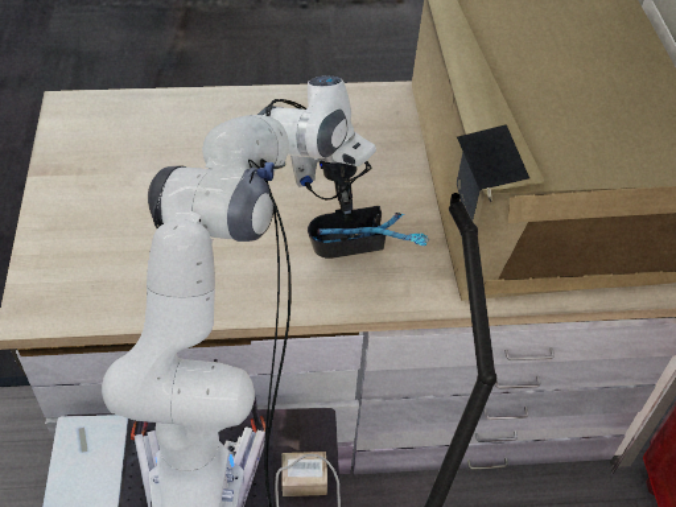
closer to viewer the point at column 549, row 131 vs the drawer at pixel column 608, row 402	the point at column 549, row 131
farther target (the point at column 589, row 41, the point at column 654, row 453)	the point at column 654, row 453
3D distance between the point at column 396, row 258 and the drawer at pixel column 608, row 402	0.72 m
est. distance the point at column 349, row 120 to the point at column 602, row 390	0.99 m
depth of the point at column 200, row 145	2.26 m
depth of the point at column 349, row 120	1.83 m
